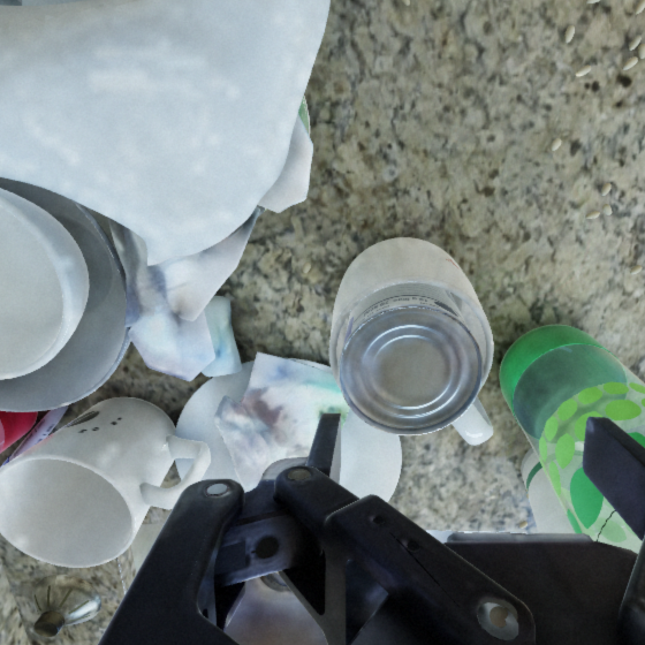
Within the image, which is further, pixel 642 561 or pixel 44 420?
pixel 44 420

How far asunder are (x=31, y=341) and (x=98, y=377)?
0.059 m

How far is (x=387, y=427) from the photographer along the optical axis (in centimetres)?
23.0

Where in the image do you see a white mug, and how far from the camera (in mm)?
(78, 516), 368 mm

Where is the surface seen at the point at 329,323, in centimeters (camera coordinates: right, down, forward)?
(1.4, -0.1, 33.8)

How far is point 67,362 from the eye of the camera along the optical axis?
0.352 m

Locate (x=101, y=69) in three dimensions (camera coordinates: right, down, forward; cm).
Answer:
(-6.4, -7.9, 14.2)

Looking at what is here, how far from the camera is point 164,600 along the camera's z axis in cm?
7.6

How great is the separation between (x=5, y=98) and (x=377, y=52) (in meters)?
0.212

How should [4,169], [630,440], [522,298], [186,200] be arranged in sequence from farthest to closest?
1. [522,298]
2. [186,200]
3. [4,169]
4. [630,440]

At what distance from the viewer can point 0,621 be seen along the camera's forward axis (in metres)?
0.486

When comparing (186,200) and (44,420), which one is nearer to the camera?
(186,200)

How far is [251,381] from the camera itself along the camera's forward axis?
328mm

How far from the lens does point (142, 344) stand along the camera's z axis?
286 mm

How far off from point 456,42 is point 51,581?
1.945 feet

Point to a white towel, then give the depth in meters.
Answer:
(166, 65), 0.150 meters

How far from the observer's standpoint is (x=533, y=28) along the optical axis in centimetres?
24.3

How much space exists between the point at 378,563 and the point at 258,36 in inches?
6.52

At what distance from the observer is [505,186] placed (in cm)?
27.9
